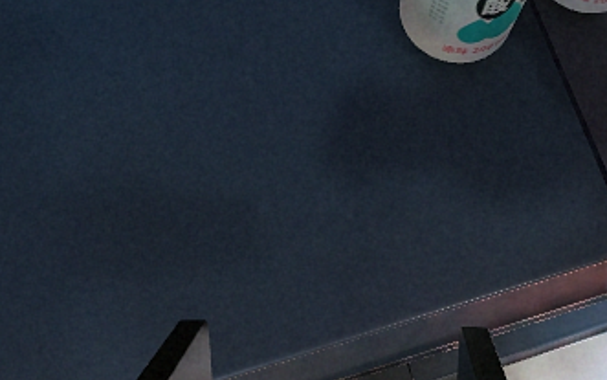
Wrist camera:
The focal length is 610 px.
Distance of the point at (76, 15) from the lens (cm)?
33.0 cm

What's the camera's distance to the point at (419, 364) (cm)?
104.3 cm

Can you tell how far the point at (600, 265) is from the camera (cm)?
28.4 cm

